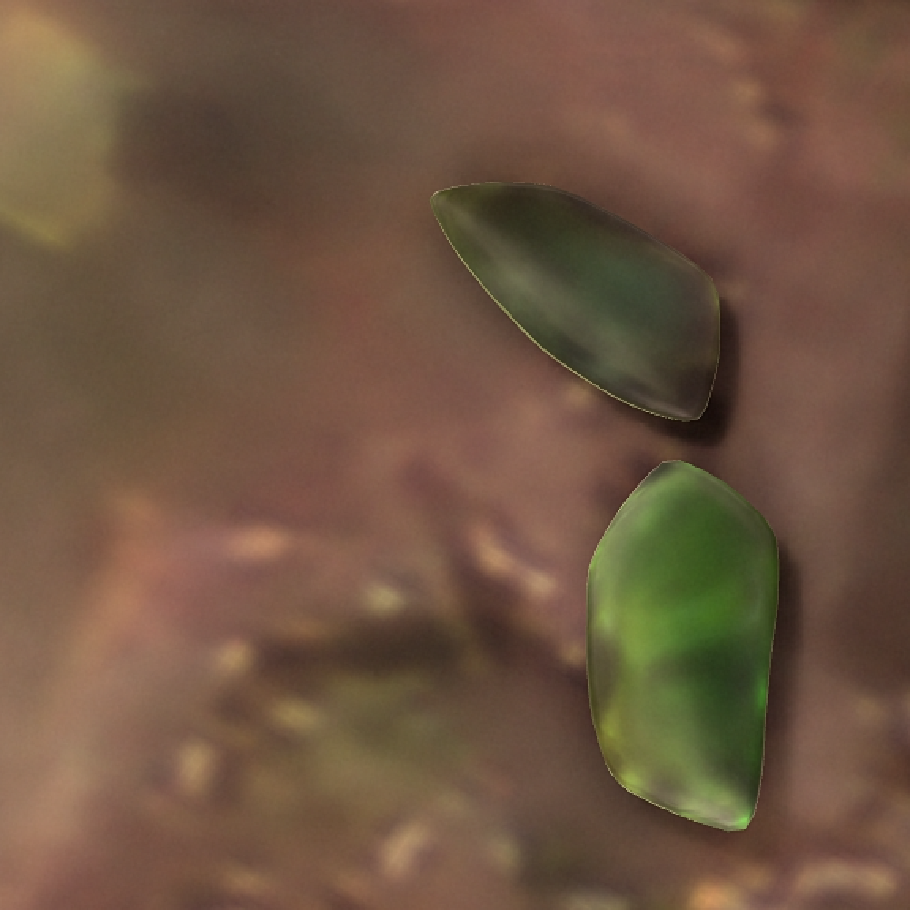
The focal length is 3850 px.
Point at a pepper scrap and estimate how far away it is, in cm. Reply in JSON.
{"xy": [632, 304], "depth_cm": 53.5}
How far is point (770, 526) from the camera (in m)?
0.525
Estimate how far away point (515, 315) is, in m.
0.538
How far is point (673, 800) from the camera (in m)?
0.509
